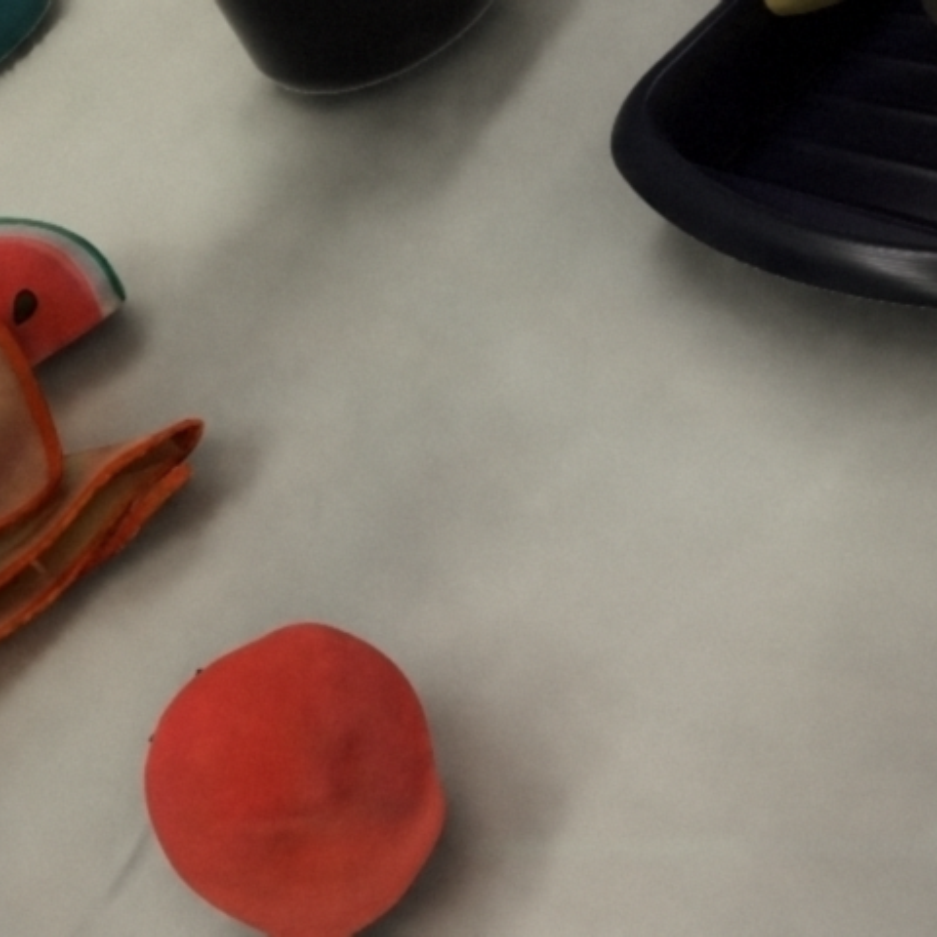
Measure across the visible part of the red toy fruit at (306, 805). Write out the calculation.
Real size ~ 5.4 cm
Edges: (229, 652), (366, 924)
Size in the image = sqrt((366 - 229)**2 + (924 - 652)**2) = 305 px
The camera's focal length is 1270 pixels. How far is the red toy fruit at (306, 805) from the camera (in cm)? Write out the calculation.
Depth = focal length * real size / size in the image = 1270 * 5.4 / 305 = 22.5 cm
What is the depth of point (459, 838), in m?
0.242
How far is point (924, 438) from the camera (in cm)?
25.6
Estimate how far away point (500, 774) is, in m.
0.247
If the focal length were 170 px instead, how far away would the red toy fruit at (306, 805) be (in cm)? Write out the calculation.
Depth = focal length * real size / size in the image = 170 * 5.4 / 305 = 3.0 cm
